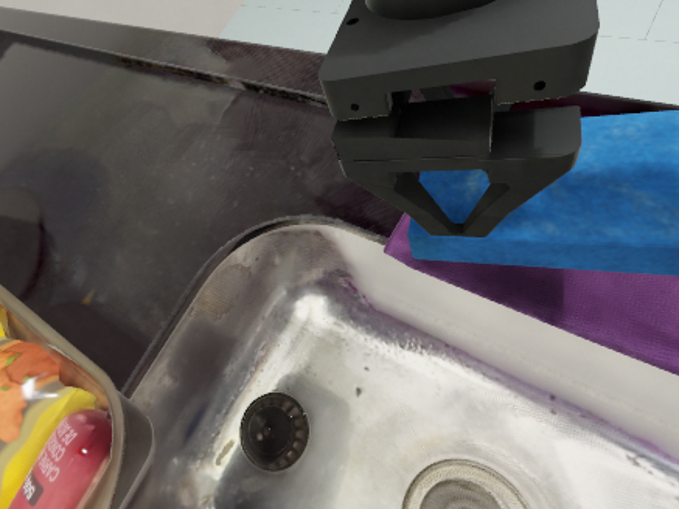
What distance separates the black sink strainer plug at [274, 446] from the camera?
Options: 0.226 meters | 0.417 meters
Answer: 0.417 meters
Less than 0.7 meters between the lens and the spot at pixel [421, 287]?
Options: Yes | No
Answer: Yes
Give me the range from the camera to the spot at pixel [359, 478].
Options: 0.091 meters | 0.409 meters | 0.193 meters | 0.868 meters
Answer: 0.409 meters
Depth estimate for the spot at pixel [378, 159], please.
Options: 0.207 meters | 0.345 meters | 0.576 meters | 0.124 meters
Answer: 0.124 meters
